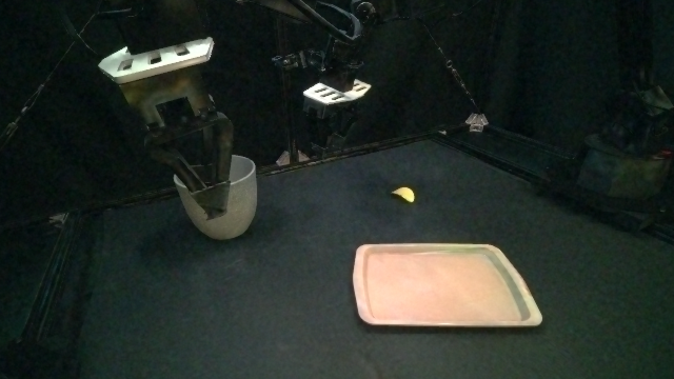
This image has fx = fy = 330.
Which one is less deep in the scene, the spot at 537,177 or the shallow rectangular dish seen at 479,279? Answer: shallow rectangular dish seen at 479,279
What margin of depth does the spot at 229,41 have over the spot at 42,37 in meters? Just the number. Answer: 0.130
What's the range from the camera to the spot at 93,141 in meters? Just the number. Answer: 0.602
In this image, is the spot at 111,236 over 1 metre away from the camera? Answer: no
